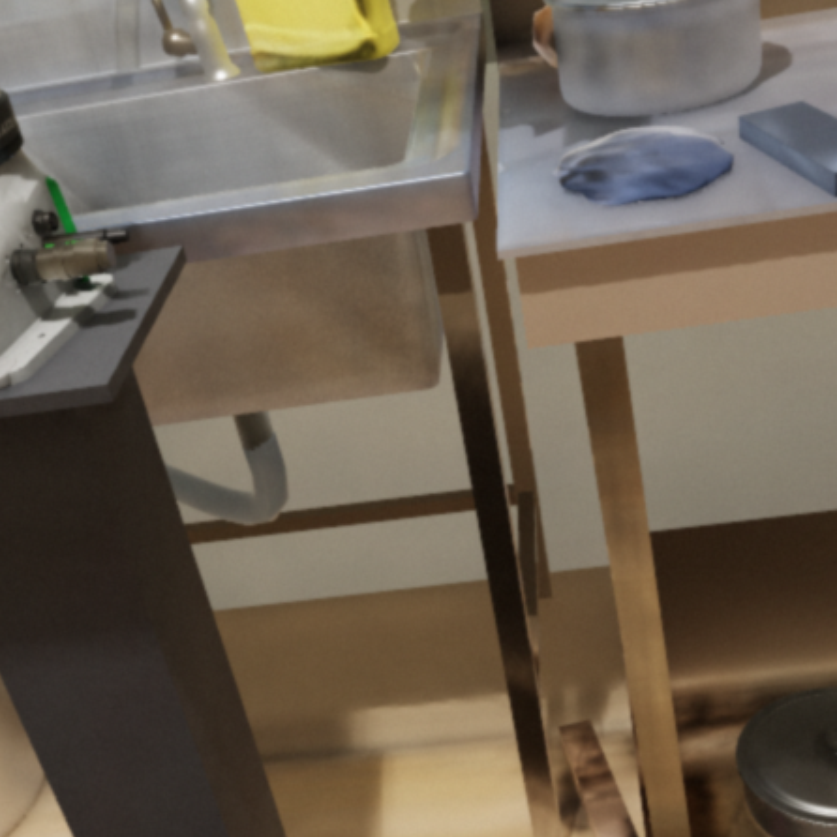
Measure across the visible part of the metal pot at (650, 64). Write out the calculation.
Actual span ≈ 16.1 cm
Edge pixels: (557, 62), (759, 34)
Span in the image = sqrt((759 - 557)^2 + (62 - 34)^2) = 204 px
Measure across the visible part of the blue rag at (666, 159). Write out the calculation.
Actual span ≈ 12.4 cm
Edge pixels: (555, 177), (729, 150)
Span in the image = sqrt((729 - 555)^2 + (177 - 150)^2) = 176 px
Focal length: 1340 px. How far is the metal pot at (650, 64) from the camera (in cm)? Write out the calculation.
Depth = focal length * actual span / span in the image = 1340 * 16.1 / 204 = 105.8 cm
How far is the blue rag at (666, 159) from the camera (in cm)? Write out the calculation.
Depth = focal length * actual span / span in the image = 1340 * 12.4 / 176 = 94.4 cm
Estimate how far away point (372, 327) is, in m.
1.21
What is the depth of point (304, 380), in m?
1.25
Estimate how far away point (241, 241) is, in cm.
108.6
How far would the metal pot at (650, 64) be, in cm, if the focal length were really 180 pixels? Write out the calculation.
Depth = focal length * actual span / span in the image = 180 * 16.1 / 204 = 14.2 cm
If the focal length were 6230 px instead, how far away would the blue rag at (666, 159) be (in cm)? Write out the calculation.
Depth = focal length * actual span / span in the image = 6230 * 12.4 / 176 = 438.9 cm
